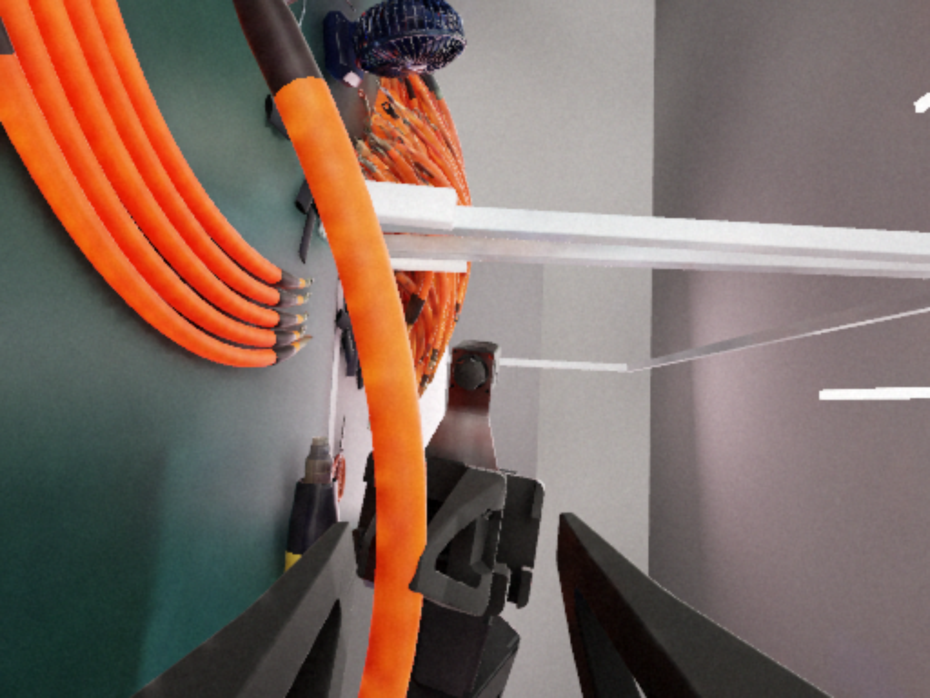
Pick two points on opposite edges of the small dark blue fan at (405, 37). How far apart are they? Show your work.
Real size ~ 19.7 cm
Edge pixels: (323, 51), (462, 28)
Size in the image = sqrt((462 - 323)**2 + (51 - 28)**2) = 141 px
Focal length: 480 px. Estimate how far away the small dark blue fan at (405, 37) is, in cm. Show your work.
Distance from the camera = focal length * real size / size in the image = 480 * 19.7 / 141 = 67.1 cm
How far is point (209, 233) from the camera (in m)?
0.42
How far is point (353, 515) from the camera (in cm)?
97.4
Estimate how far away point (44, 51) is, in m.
0.24
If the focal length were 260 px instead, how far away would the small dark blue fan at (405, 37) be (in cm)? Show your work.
Distance from the camera = focal length * real size / size in the image = 260 * 19.7 / 141 = 36.3 cm
